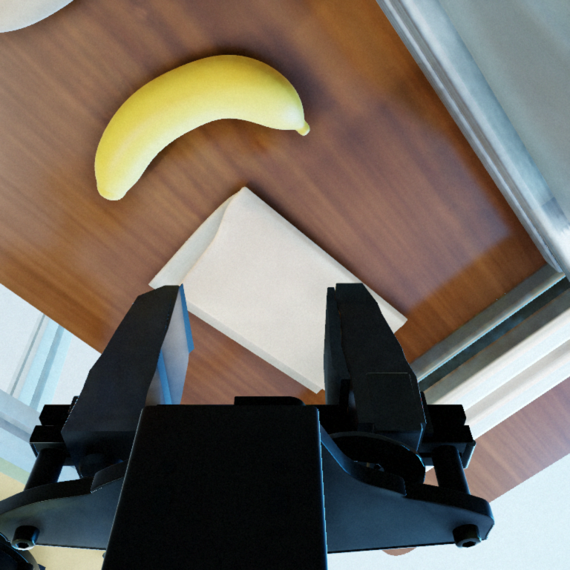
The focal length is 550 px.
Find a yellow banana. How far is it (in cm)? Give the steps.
Pixel: (168, 104)
Edges: (96, 151), (290, 83)
Span in the image = √((290 − 96)² + (151 − 83)²) = 206 px
Actual span ≈ 7.7 cm
Depth = focal length × actual span / span in the image = 550 × 7.7 / 206 = 20.6 cm
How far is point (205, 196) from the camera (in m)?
0.245
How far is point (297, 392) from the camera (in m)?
0.311
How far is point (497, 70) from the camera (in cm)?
17.6
